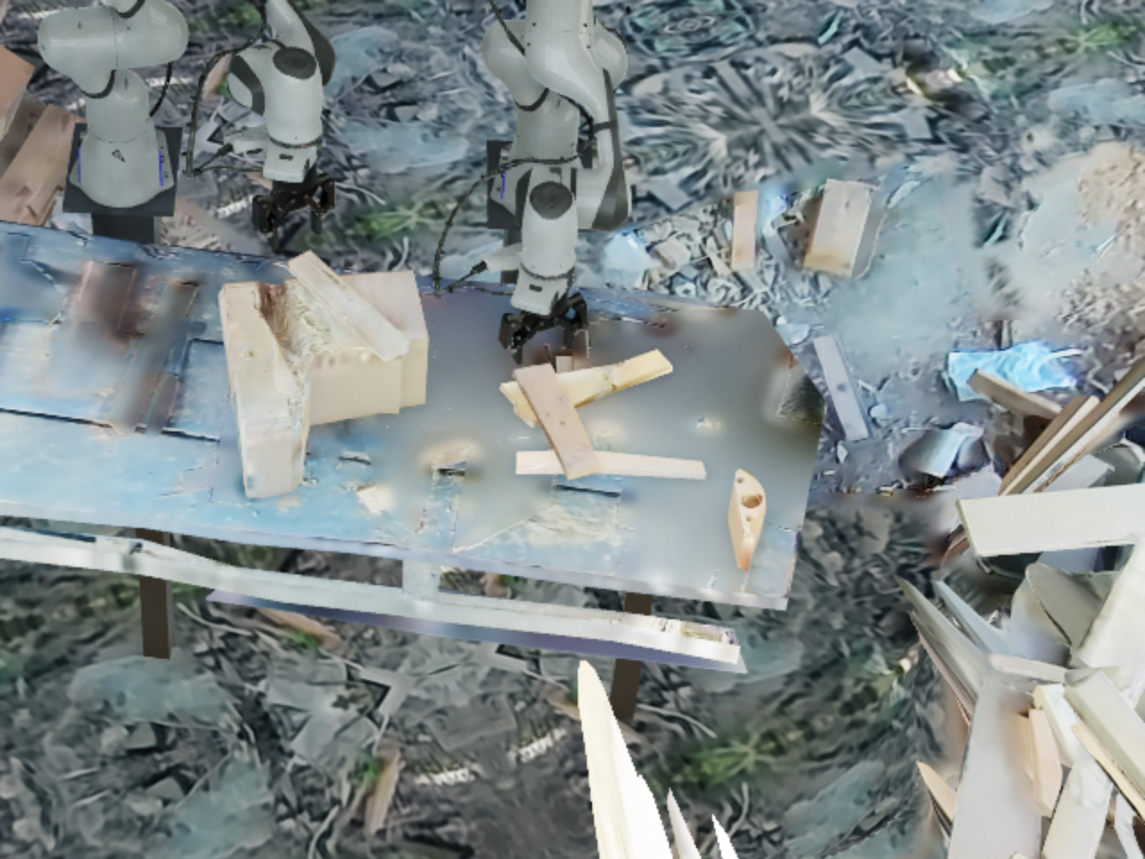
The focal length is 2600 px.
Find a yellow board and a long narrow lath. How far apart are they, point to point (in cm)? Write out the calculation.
Yellow board: at (576, 387), depth ≈ 447.0 cm
Long narrow lath: at (689, 467), depth ≈ 436.3 cm
Difference across the image ≈ 23.3 cm
Depth difference = 447.0 - 436.3 = 10.7 cm
Total distance = √(difference across the image² + depth difference²) = √(23.3² + 10.7²) = 25.6 cm
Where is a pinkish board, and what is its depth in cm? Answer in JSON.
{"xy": [559, 416], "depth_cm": 440.3}
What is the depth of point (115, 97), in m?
4.535
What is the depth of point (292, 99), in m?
4.045
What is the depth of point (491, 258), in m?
4.212
